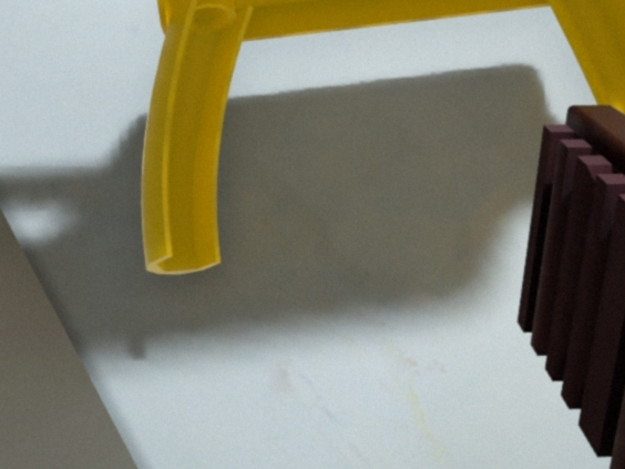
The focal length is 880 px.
<question>Please compare the yellow leg at 623,81 and the surface at 590,339 and say which is nearer to the camera.</question>
<answer>the surface at 590,339</answer>
<question>Checking: how far is the surface at 604,230 from my camera right now? A rough figure will do.</question>
<answer>7 centimetres</answer>
<question>Tell me whether the surface at 591,192 is closer to the camera than the surface at 154,145. (Y/N)</question>
<answer>Y</answer>
<question>what depth is the surface at 596,138 at
A rough figure will do.</question>
<answer>7 centimetres</answer>
